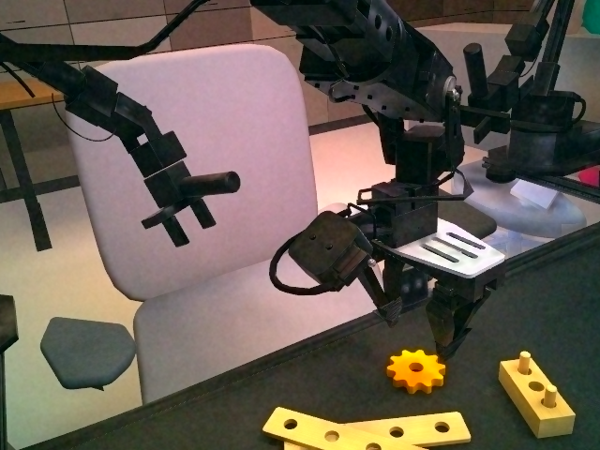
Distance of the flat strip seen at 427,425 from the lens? 0.437 m
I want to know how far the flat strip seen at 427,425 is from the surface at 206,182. 0.331 m
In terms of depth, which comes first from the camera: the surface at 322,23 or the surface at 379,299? The surface at 322,23
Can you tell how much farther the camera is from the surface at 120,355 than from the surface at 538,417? 0.419 m
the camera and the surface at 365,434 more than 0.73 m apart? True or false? False
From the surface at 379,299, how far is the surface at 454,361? 0.101 m
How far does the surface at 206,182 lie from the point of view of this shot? 0.582 m
